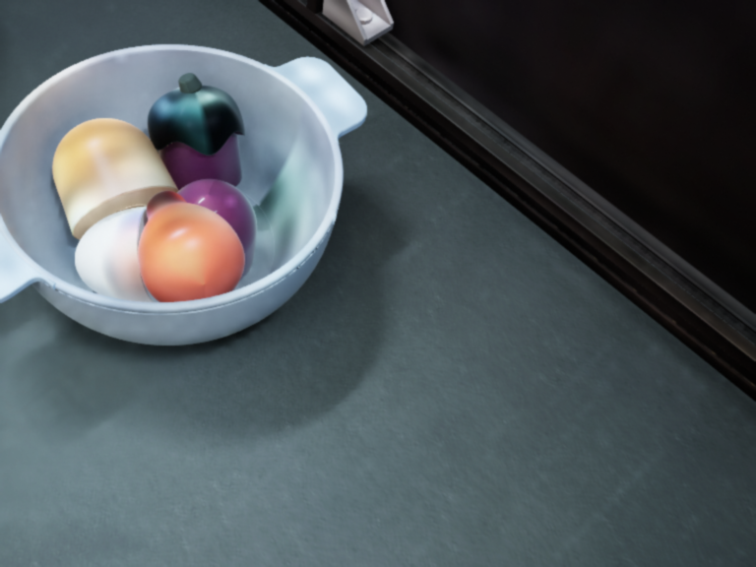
To grasp the orange toy food @ (195,235), what opening width is needed? I need it in mm. Approximately 32 millimetres
